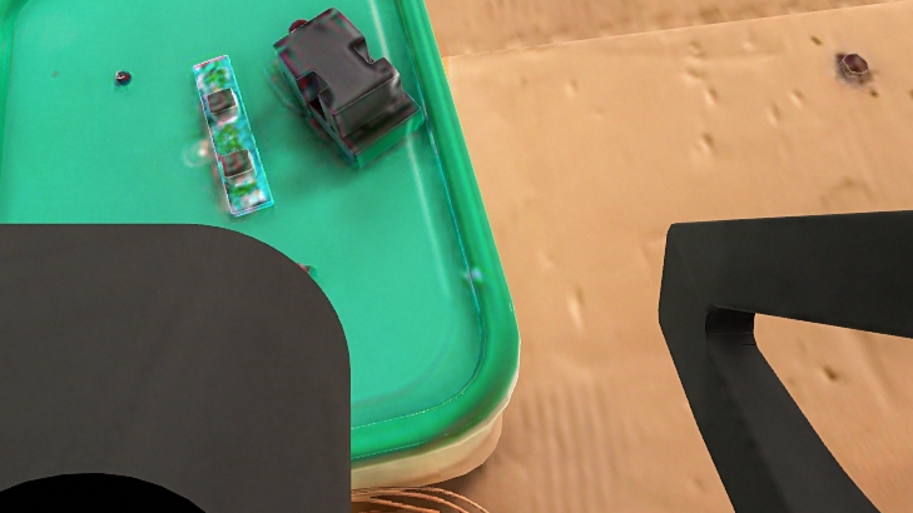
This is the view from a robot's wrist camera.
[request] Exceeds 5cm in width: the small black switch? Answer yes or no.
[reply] No
